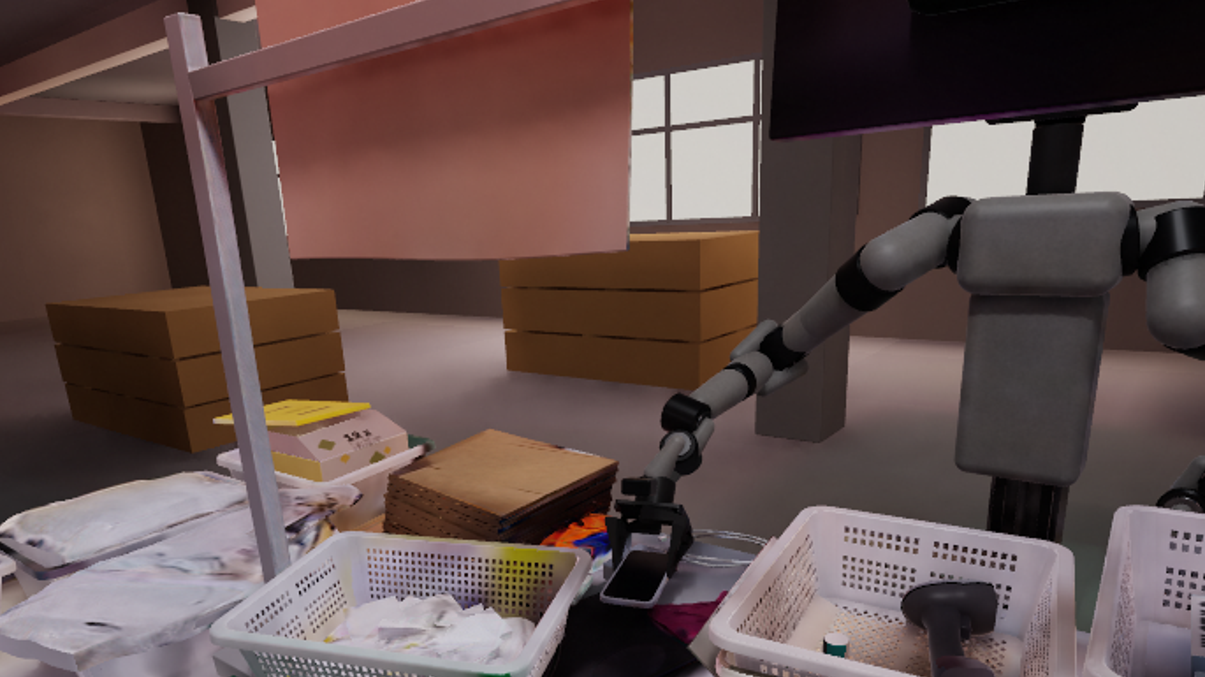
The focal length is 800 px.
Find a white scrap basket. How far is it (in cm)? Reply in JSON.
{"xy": [350, 567], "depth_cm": 118.0}
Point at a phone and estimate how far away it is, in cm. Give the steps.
Pixel: (641, 568)
Edges: (612, 576), (666, 581)
Apparent size = √((666 - 612)² + (581 - 576)²) = 54 px
True size ≈ 7.9 cm
Depth = focal length · true size / apparent size = 800 · 7.9 / 54 = 117.0 cm
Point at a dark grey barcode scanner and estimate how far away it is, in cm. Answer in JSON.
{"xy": [936, 612], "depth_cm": 93.1}
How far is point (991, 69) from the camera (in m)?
0.500
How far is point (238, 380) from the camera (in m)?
1.069
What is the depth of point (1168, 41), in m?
0.446
